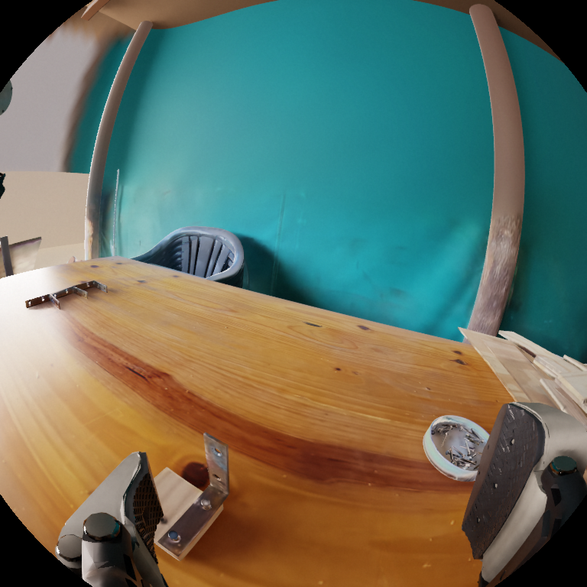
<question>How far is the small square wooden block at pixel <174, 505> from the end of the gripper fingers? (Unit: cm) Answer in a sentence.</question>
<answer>The gap is 11.7cm.</answer>
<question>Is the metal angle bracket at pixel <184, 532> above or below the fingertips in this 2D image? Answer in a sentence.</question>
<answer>The metal angle bracket at pixel <184, 532> appears below the fingertips in the 2D image.</answer>
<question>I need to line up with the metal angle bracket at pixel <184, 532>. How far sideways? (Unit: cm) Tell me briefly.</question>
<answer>About 7.7cm to the left, I think.</answer>
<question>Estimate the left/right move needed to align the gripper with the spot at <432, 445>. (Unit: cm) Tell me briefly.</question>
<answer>From here, 12.1cm to the right.</answer>
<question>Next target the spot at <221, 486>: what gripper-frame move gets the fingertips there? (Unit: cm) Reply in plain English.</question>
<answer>6.0cm to the left, 6.1cm down and 4.4cm forward, relative to the hand.</answer>
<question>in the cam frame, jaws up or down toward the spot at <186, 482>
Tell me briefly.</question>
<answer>In the picture, down.</answer>
